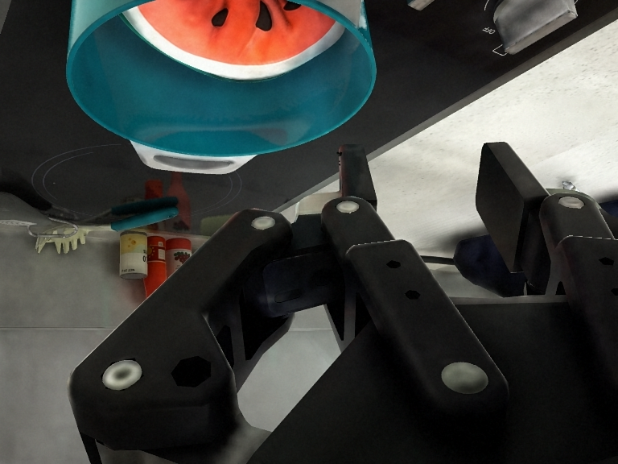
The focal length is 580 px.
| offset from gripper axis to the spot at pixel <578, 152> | Right: 0.219 m, down: 0.136 m |
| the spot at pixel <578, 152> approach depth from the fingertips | 0.340 m |
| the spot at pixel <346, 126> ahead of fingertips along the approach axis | 0.257 m |
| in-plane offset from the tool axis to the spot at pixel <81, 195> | Left: 0.232 m, down: 0.161 m |
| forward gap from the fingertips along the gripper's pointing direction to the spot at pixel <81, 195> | 0.305 m |
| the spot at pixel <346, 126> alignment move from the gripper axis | Left: 0.003 m, down: 0.080 m |
